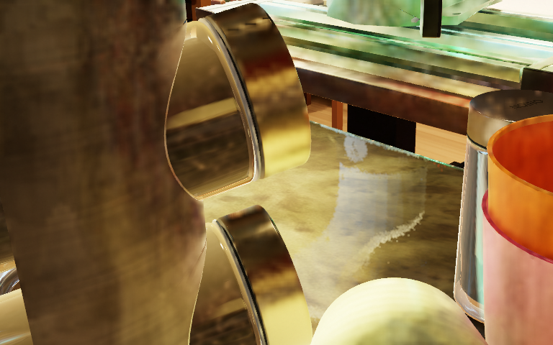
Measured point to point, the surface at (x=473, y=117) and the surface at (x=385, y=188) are 155 mm apart.
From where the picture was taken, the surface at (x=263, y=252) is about 182 mm away.
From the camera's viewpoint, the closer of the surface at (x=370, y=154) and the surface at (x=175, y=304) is the surface at (x=175, y=304).
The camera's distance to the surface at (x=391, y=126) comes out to 819 mm.
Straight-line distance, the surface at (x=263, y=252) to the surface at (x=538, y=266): 73 mm.
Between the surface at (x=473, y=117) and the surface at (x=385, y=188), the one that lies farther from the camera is the surface at (x=385, y=188).
